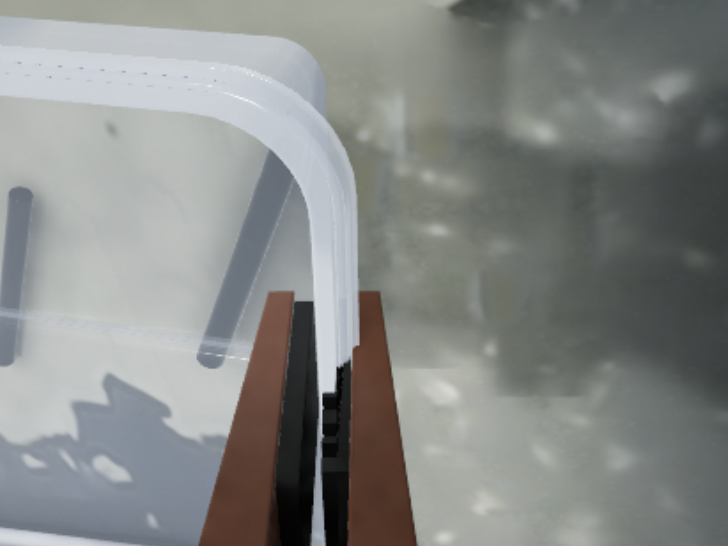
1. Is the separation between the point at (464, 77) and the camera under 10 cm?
no
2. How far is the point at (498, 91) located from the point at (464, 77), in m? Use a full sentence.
The direct distance between the point at (498, 91) and the point at (464, 77) works out to 0.008 m.
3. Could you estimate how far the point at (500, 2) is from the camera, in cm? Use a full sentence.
From where the picture was taken, the point at (500, 2) is about 18.0 cm away.
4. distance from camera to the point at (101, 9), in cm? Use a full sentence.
Relative to the camera, the point at (101, 9) sits at a depth of 20.3 cm.
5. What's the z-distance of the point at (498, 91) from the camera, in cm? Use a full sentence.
The range from the camera to the point at (498, 91) is 19.3 cm.
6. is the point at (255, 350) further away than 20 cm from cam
no
